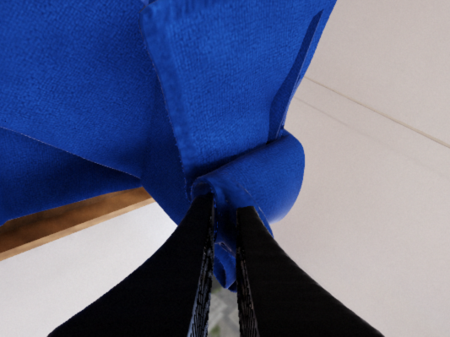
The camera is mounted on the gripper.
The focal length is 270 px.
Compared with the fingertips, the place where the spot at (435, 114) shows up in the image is higher.
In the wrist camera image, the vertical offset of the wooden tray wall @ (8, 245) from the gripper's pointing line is 3.0 inches down.
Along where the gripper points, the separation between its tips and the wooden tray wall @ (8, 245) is 1.9 inches.
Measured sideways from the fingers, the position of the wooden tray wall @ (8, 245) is 5.9 inches to the left.
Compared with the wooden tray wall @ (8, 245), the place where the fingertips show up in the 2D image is higher.
